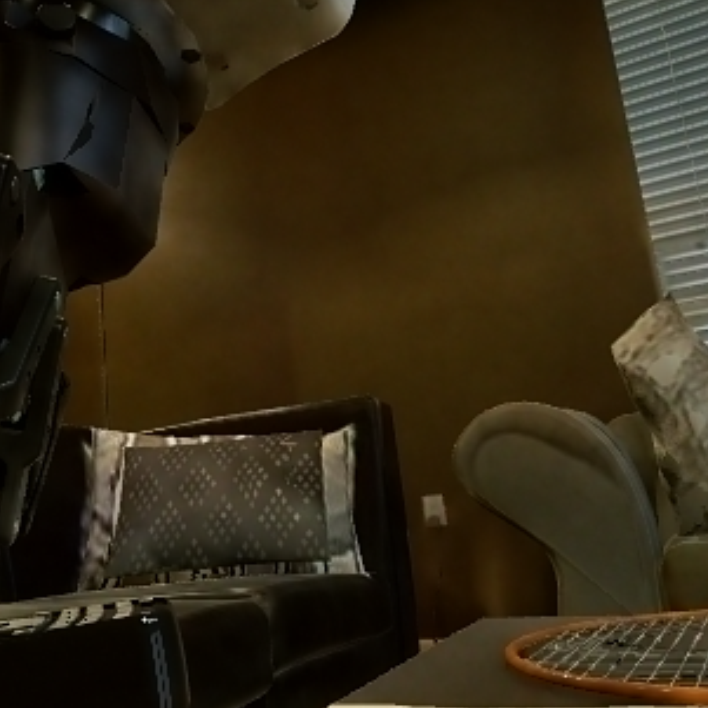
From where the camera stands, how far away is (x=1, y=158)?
5.61 inches

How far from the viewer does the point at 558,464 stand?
4.866 feet

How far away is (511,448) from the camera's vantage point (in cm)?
150.7

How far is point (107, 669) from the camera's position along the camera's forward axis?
0.152 meters

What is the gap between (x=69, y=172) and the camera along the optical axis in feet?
0.643
